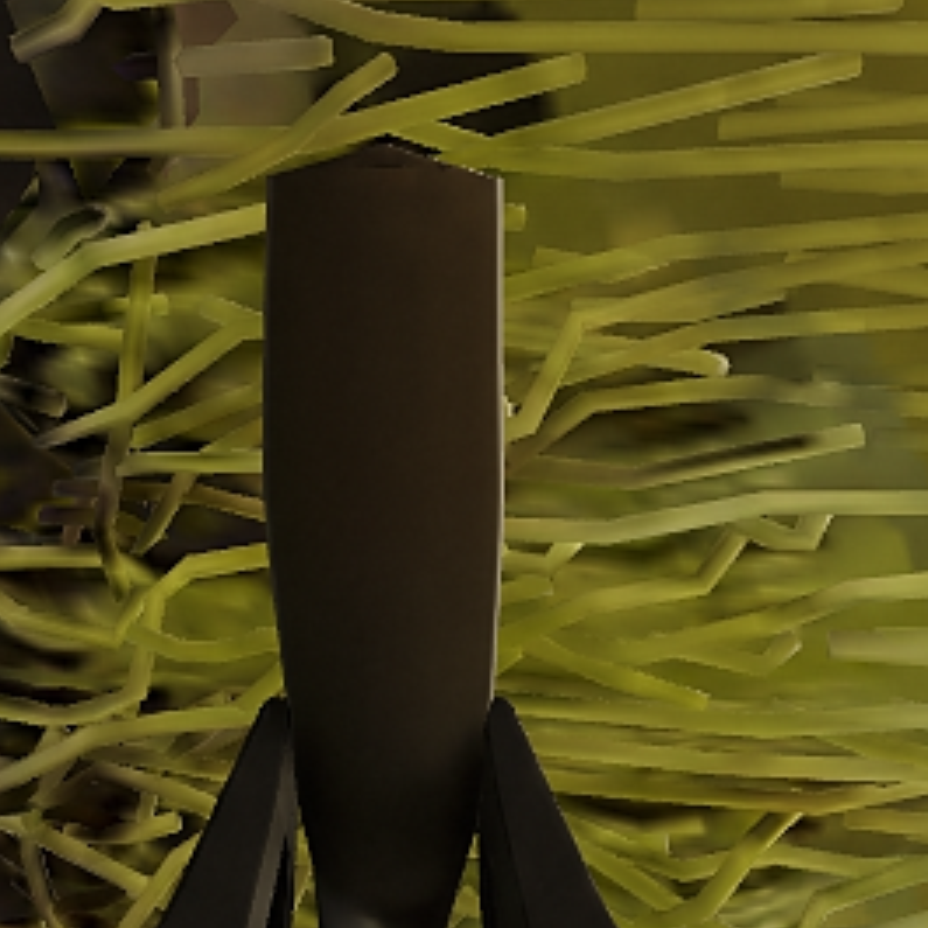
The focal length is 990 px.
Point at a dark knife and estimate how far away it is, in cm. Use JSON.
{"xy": [390, 789], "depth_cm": 10.9}
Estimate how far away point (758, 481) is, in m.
0.14
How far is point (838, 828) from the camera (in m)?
0.15
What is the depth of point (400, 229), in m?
0.09
